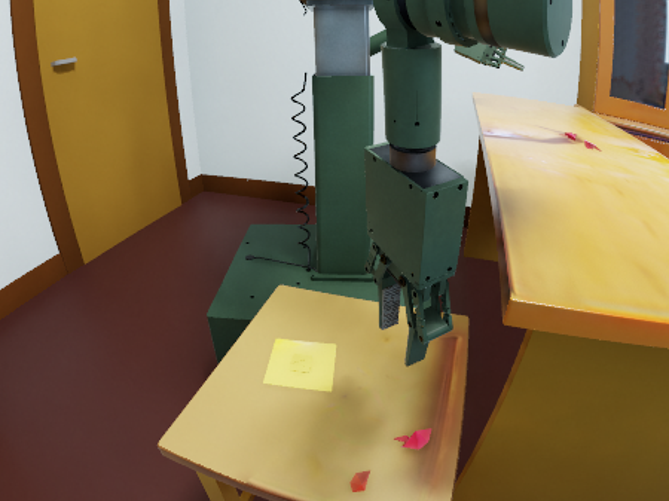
Let's figure out how wide the yellow paper square is. Reply in plain English.
Looks like 10 centimetres.
Give the 3D distance separating the wooden stool at (268,457) and the yellow paper square at (277,376). Reply in plain English.
14 centimetres or so.
Which of the two, the yellow paper square or the wooden stool, is further from the camera? Reply in plain English.
The yellow paper square is farther.
